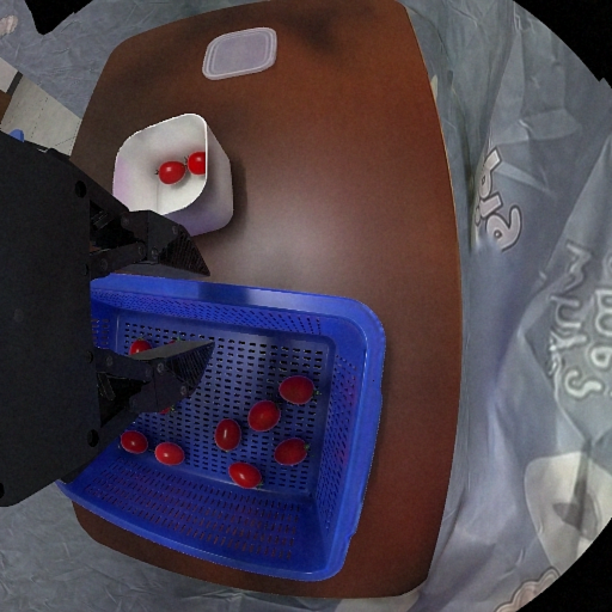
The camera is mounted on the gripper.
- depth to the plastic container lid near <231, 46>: 35.5 cm
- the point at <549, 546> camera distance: 13.2 cm
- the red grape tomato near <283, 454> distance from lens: 28.5 cm
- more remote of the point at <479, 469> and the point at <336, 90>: The point at <336, 90>
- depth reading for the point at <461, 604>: 16.0 cm
